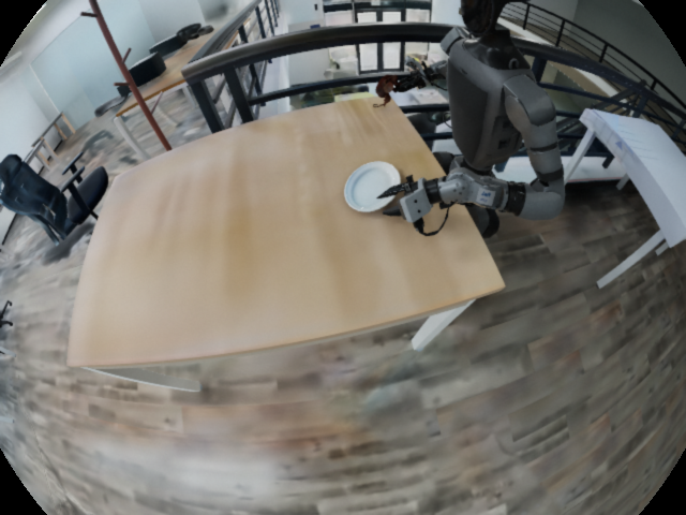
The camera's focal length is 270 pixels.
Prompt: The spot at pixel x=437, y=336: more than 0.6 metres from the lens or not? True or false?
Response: True

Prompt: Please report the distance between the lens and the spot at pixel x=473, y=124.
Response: The depth is 0.473 metres.

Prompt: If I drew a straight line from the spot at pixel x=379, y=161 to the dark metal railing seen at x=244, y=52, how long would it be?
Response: I'd say 0.642 metres.

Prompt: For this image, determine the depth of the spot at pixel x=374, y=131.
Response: 0.770 metres from the camera.

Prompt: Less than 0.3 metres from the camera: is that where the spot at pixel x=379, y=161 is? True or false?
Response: False

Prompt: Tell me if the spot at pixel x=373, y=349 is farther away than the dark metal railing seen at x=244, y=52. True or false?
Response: True

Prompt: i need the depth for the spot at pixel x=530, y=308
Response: Roughly 1.184 metres.

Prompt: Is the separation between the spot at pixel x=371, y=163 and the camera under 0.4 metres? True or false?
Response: False

